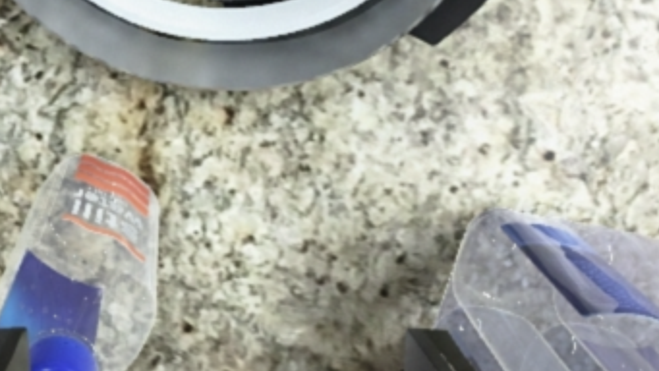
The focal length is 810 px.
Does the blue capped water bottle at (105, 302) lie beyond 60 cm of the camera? Nope.
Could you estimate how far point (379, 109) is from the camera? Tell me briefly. Point (379, 109) has a depth from the camera of 45.1 cm.
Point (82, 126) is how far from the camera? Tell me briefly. The picture puts point (82, 126) at a depth of 42.3 cm.
